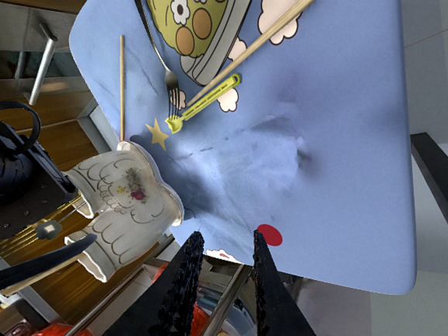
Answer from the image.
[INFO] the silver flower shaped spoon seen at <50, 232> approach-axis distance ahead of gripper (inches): 4
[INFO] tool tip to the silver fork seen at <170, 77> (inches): 9
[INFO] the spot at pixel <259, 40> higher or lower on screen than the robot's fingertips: higher
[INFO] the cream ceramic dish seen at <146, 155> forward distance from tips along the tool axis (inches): 9
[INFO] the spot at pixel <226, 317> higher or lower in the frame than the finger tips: lower
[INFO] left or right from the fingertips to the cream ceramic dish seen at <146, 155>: left
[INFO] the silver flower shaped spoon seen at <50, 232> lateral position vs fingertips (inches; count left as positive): 12
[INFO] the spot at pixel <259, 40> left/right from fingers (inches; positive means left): -1
